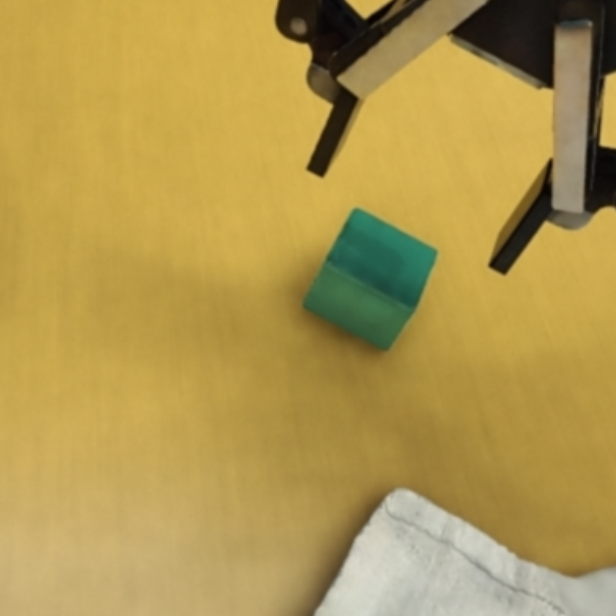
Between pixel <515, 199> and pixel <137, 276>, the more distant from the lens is pixel <515, 199>.
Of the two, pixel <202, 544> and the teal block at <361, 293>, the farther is the teal block at <361, 293>.
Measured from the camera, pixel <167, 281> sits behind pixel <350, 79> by 68 mm.
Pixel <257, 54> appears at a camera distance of 430 mm.
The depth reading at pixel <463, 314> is 366 mm.
